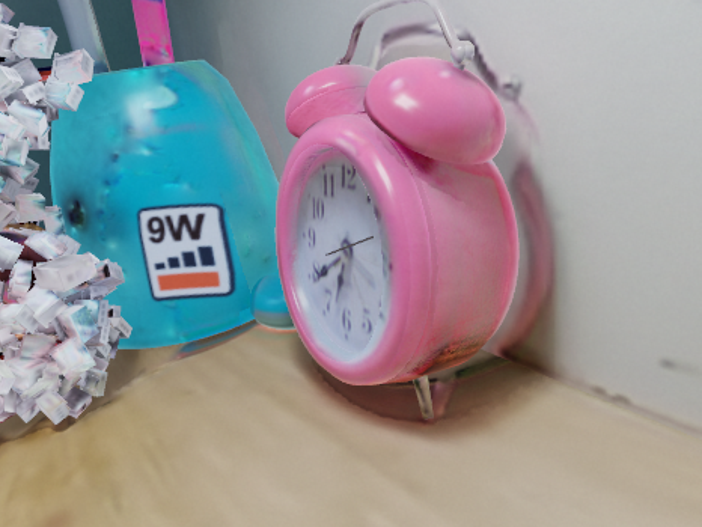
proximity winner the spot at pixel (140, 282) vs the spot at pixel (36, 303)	spot at pixel (36, 303)
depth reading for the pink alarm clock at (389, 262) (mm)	136
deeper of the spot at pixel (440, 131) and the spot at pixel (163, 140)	spot at pixel (163, 140)
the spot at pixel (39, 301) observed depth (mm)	178
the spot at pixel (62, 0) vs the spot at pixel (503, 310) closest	spot at pixel (503, 310)
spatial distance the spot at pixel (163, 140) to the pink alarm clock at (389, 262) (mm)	126
